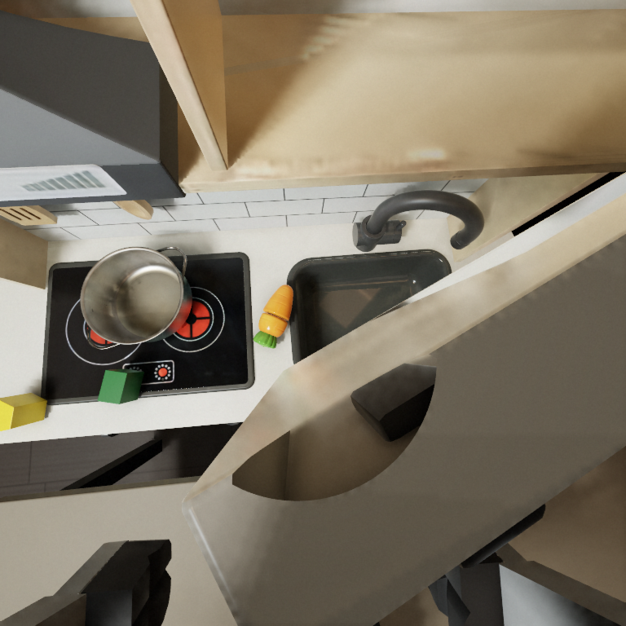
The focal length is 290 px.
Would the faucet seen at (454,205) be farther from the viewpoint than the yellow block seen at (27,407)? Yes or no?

No.

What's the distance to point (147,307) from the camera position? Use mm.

393 millimeters.

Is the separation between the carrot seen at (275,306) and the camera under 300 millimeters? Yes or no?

No.

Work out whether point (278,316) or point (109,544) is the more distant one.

Point (278,316).

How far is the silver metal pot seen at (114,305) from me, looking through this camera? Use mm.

389 millimeters.

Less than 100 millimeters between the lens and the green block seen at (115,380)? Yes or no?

No.

